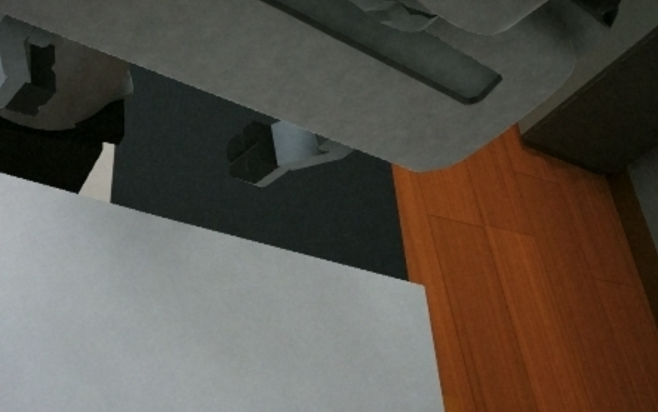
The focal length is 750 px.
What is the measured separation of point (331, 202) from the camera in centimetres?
187.4

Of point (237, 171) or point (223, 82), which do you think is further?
point (237, 171)

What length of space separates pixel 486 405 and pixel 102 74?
141.5 centimetres

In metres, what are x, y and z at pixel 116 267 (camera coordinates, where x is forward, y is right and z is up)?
(0.551, -0.159, -0.046)

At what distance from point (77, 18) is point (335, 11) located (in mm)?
66

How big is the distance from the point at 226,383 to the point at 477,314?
148.8cm

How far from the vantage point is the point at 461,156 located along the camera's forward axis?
0.277m

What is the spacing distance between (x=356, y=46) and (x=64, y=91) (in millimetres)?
486

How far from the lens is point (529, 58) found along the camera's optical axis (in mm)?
231

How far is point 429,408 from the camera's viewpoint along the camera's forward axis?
649 millimetres

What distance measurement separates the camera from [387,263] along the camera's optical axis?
1.871 metres

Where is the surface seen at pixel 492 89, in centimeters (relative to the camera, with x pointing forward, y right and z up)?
(24.3, 5.2, 3.7)

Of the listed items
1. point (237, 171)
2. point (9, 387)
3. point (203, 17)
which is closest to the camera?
point (203, 17)

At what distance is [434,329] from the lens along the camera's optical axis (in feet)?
6.037

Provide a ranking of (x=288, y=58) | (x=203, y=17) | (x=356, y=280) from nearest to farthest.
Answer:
(x=203, y=17), (x=288, y=58), (x=356, y=280)

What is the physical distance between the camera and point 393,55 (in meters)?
0.222

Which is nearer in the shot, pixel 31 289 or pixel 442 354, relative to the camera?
pixel 31 289

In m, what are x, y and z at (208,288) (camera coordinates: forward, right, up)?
(0.587, -0.096, -0.065)

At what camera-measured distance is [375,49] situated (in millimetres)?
218

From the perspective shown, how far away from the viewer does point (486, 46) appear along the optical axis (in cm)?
22.2

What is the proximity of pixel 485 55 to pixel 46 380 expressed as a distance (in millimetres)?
376

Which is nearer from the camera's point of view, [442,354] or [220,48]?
[220,48]

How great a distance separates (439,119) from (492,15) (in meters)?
0.082
